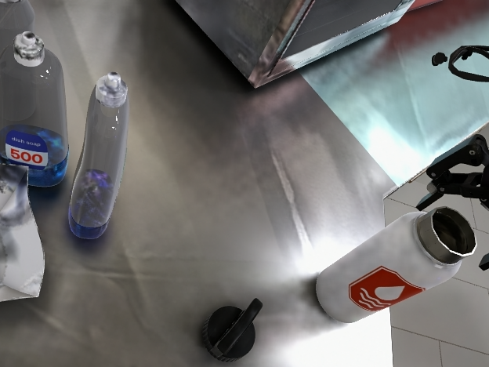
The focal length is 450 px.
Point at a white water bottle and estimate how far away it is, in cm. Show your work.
Location: (396, 276)
Endpoints: (379, 231), (411, 296)
Size in pixels = √((411 - 379)² + (296 - 231)²) = 72 px
True size ≈ 8.8 cm
Depth = focal length × true size / size in pixels = 450 × 8.8 / 72 = 55.0 cm
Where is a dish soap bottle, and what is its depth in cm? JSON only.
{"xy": [103, 174], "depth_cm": 47.0}
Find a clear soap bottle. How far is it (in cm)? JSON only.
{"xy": [41, 99], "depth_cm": 47.4}
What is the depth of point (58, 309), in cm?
55.3
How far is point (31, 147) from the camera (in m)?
0.542
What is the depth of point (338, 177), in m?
0.826
